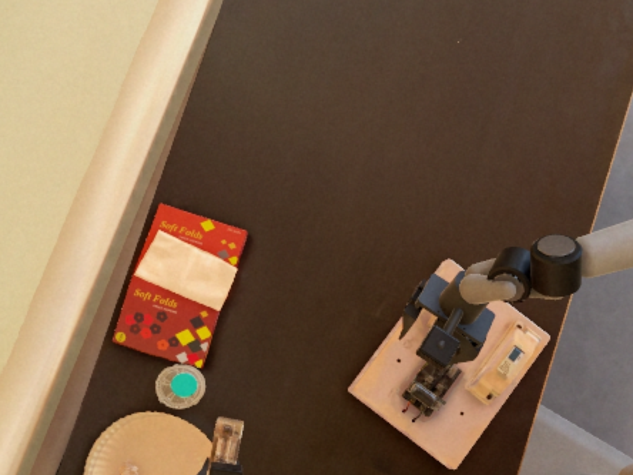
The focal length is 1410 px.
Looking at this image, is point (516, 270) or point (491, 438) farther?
point (491, 438)

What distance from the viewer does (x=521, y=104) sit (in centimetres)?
213.9

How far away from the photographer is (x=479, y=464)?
2.065 meters

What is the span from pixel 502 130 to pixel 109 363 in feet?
2.239

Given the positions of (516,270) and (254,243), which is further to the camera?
(254,243)

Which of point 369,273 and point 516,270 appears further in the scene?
point 369,273

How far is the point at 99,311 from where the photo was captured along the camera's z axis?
7.617 ft

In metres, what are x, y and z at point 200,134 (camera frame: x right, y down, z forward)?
(-0.172, -0.152, 2.082)

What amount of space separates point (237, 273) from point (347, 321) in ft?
0.579

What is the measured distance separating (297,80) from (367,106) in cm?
11.2

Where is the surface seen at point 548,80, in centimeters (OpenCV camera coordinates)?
(35.4, -24.0, 214.8)

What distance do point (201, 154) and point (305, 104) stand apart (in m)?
0.173

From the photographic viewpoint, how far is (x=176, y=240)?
2.033m

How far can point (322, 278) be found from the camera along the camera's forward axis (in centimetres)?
207.5

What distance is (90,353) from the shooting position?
8.185ft

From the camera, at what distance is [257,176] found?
208.4 cm

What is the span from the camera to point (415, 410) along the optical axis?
202.5cm

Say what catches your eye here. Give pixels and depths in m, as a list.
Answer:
- red tissue box (139, 324): 2.016 m
- cream tissue (193, 267): 2.032 m
